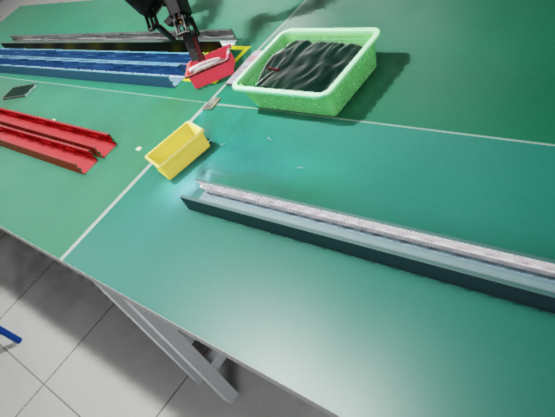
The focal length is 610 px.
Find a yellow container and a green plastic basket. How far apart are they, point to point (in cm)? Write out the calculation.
Yellow container: pixel (171, 157), depth ≈ 152.4 cm
Green plastic basket: pixel (324, 98), depth ≈ 138.5 cm
Gap across the image ≈ 39.1 cm
Depth gap = 152.4 - 138.5 = 13.9 cm
Straight-line distance = √(gap across the image² + depth gap²) = √(39.1² + 13.9²) = 41.5 cm
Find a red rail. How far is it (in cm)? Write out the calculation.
Location: (76, 157)
Edges: (43, 160), (50, 139)
Apparent size = √((50 - 43)² + (160 - 139)²) = 22 px
Actual size ≈ 7.3 cm
Distance = focal length · actual size / apparent size = 610 · 7.3 / 22 = 202.4 cm
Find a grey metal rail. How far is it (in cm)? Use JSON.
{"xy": [277, 212], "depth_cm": 128.5}
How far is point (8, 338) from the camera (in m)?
2.605
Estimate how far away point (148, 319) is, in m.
1.637
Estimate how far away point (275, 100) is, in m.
1.524
